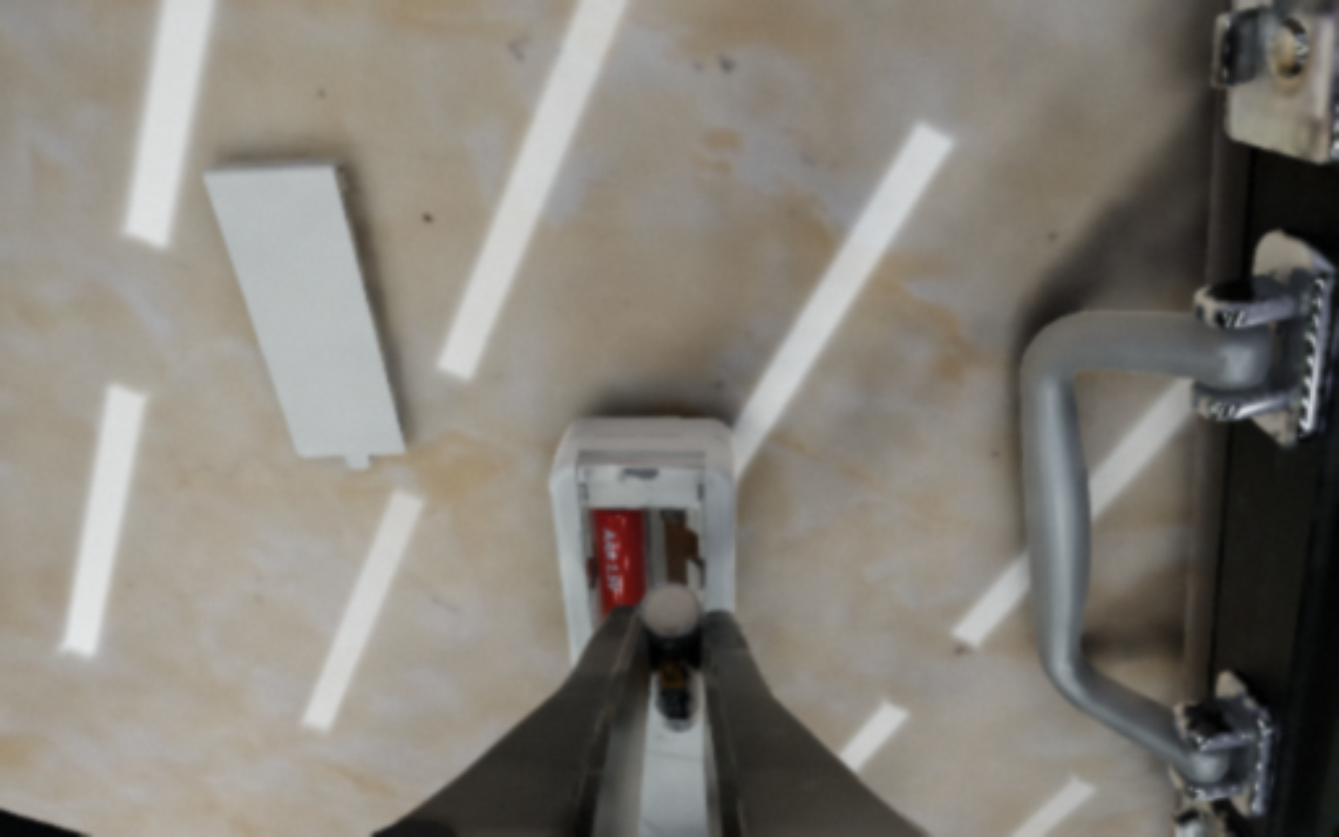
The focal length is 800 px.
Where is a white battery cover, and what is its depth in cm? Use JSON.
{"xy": [257, 218], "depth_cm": 14.6}
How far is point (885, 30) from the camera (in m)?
0.134
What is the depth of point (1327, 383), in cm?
12.3
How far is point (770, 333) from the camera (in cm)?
16.0
